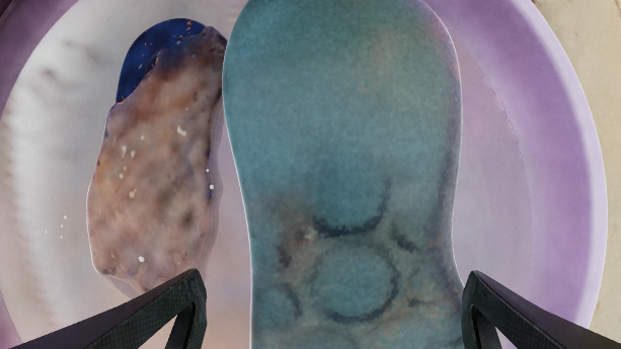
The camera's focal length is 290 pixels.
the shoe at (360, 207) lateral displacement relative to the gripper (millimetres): 10 right
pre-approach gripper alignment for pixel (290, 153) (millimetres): 15 left, 40 up
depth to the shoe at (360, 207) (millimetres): 105
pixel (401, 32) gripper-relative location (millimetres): 27 right, 84 up, 50 forward
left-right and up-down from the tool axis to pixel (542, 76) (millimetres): 102 right, 74 up
